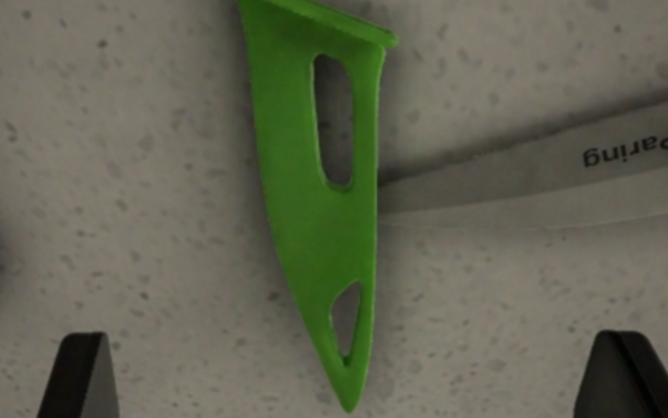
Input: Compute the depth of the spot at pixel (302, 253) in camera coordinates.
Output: The camera is 17.7 cm from the spot at pixel (302, 253).
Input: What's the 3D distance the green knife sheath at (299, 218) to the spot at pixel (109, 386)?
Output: ~6.9 cm
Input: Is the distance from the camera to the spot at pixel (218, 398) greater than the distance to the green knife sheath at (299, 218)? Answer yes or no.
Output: yes
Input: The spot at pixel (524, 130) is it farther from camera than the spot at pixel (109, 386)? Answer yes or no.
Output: yes
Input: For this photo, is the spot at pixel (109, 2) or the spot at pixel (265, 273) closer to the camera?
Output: That would be the spot at pixel (109, 2).
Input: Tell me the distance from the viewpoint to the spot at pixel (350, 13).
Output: I'd estimate 16.4 cm.
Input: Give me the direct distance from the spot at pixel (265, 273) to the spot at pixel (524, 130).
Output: Estimated: 6.9 cm.
